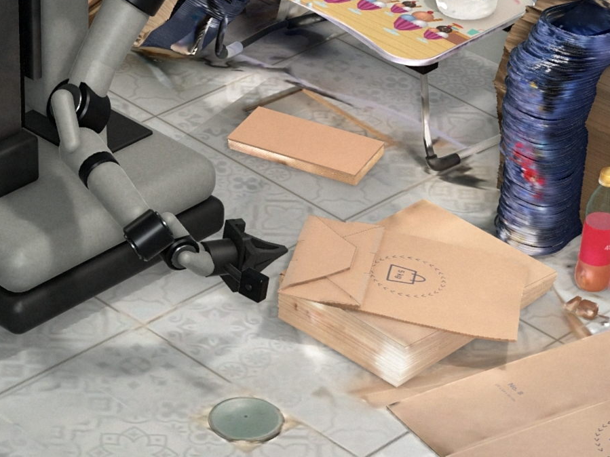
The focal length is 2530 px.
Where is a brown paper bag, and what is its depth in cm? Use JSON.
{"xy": [455, 290], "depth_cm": 422.3}
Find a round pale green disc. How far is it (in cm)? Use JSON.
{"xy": [269, 424], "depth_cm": 401.3}
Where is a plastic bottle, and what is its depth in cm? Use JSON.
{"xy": [597, 276], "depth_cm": 435.8}
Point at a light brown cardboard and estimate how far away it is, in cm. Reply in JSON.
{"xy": [287, 131], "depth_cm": 476.3}
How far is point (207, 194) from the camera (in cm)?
432.5
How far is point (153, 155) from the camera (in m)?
4.307
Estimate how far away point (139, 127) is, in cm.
437.3
